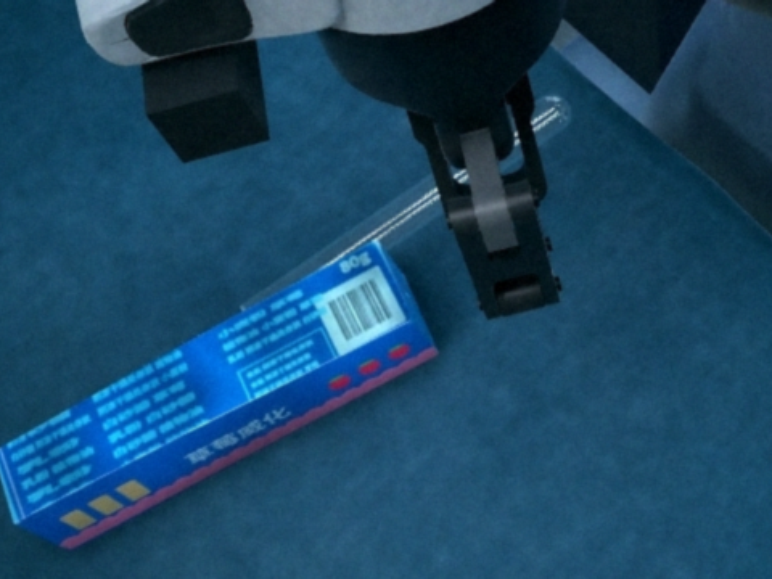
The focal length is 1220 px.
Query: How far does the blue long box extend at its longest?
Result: 21.2 cm
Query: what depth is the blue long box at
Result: 56.8 cm
